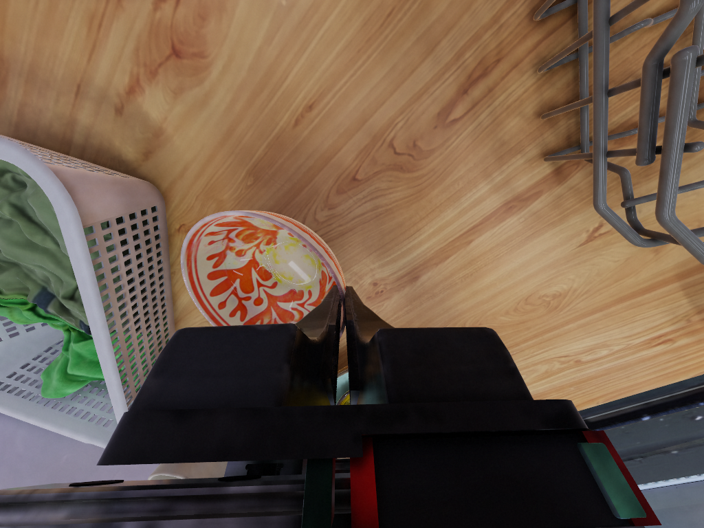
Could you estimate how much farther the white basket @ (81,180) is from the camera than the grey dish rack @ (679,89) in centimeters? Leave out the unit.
8.2
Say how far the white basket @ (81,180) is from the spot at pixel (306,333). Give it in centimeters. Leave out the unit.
22.4
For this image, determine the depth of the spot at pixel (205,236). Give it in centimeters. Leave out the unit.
14.1
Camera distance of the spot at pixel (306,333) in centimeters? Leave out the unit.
6.9
